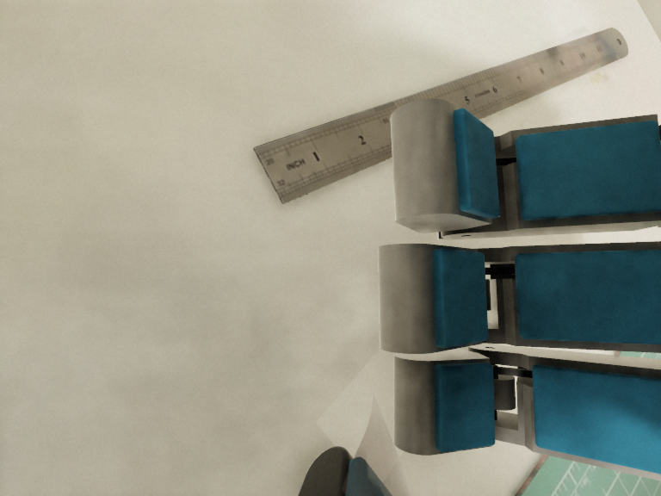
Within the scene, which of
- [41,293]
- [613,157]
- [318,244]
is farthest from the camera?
[318,244]

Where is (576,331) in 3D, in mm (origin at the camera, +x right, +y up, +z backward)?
(60, -20, -85)

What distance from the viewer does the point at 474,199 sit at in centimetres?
7.3

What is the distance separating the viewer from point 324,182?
0.490 feet

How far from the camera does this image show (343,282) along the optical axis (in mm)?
145

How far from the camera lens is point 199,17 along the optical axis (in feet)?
0.474

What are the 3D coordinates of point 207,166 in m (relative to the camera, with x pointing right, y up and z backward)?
(-0.047, 0.031, -0.133)

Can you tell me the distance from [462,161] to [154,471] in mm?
125

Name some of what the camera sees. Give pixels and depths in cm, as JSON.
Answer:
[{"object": "steel ruler", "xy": [295, 176], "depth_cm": 14.5}]

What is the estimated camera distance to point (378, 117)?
168 mm

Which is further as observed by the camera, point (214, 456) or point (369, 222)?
point (369, 222)

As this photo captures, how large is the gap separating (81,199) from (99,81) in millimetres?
45

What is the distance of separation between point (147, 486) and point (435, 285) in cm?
10.6

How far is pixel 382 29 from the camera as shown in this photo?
0.600 feet

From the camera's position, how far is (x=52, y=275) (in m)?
0.108

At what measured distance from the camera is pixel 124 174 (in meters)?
0.122

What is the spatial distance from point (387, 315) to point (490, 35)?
21.9 centimetres

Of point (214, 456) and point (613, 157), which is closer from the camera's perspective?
point (613, 157)
